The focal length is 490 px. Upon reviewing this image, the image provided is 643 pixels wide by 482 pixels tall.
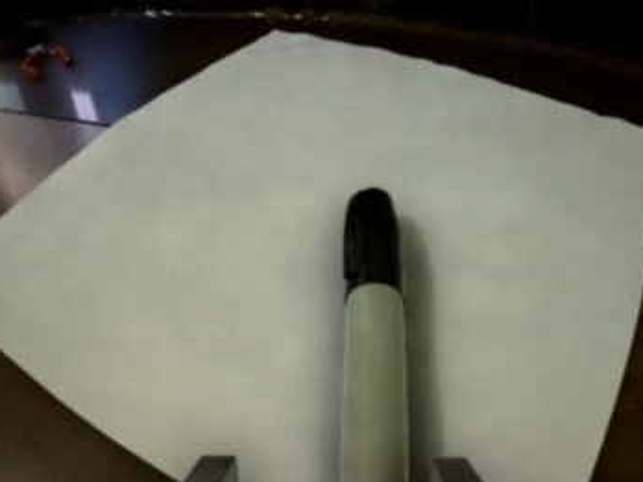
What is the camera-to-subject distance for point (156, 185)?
0.207 meters

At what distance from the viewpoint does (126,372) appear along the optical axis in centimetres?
13.6

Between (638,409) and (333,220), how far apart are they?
0.401ft

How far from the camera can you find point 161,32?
418 mm

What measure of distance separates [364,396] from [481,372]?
0.130 feet

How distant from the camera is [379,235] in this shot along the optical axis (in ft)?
0.476

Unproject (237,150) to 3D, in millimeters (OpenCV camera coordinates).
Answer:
(-39, -42, 222)

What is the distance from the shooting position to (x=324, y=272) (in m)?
0.161

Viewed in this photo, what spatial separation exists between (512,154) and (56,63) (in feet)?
1.313

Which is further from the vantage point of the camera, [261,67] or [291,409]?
[261,67]

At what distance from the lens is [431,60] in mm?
313

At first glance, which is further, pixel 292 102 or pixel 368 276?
pixel 292 102

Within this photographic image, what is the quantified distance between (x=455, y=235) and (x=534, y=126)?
103 mm

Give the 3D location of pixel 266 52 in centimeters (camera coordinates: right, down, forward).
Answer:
(-4.0, -13.5, 33.1)

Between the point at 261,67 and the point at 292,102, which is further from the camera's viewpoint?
the point at 261,67

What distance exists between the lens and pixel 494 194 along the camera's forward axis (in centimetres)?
18.5

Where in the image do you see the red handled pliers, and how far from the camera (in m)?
(28, 61), 0.382 m

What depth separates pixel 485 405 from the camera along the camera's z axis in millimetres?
120
